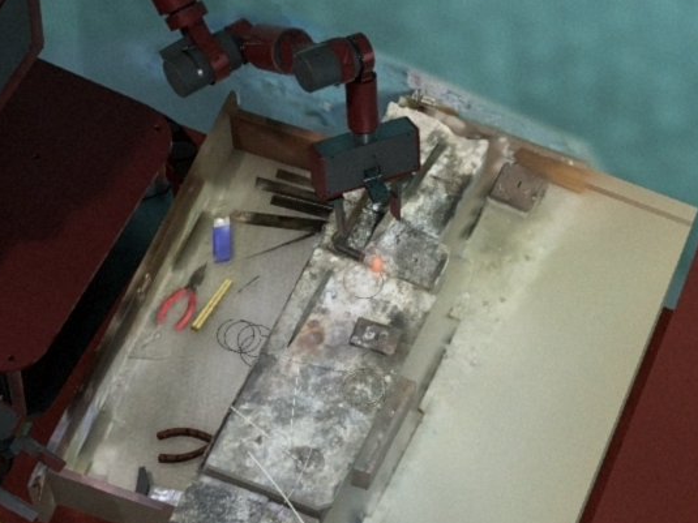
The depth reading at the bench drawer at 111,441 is 3.52 m.
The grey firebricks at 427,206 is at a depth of 3.52 m.
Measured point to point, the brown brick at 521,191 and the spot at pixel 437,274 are 0.24 m apart.
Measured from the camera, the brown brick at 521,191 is 3.61 m away.
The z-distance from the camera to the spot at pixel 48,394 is 3.57 m.
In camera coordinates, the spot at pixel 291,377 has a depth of 3.35 m.
